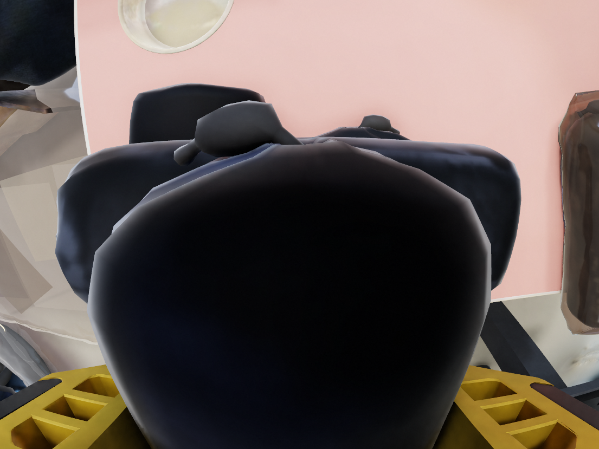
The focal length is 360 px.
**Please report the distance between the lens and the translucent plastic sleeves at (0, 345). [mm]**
476 mm

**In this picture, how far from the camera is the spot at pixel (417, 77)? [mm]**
189 mm

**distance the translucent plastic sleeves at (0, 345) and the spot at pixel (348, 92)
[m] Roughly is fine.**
0.72 m

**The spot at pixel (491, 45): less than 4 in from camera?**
No

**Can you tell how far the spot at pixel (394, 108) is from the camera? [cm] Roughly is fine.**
20 cm

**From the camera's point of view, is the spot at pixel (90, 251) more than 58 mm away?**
Yes

